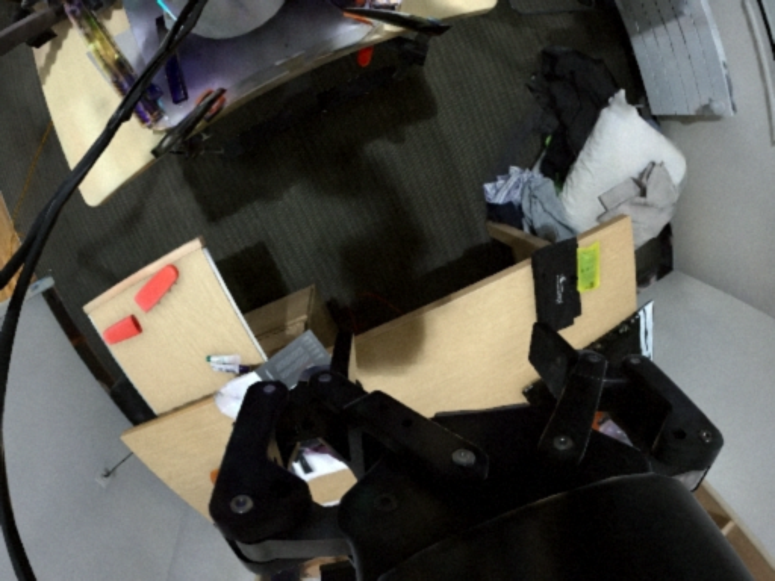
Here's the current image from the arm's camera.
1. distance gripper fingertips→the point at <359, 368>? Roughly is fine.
0.44m
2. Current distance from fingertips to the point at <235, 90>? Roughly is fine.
0.39m
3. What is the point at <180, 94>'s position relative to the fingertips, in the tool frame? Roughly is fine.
left: 0.28m, up: 0.20m, forward: 0.24m
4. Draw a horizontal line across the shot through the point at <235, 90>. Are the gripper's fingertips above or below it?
below
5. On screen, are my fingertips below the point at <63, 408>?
no
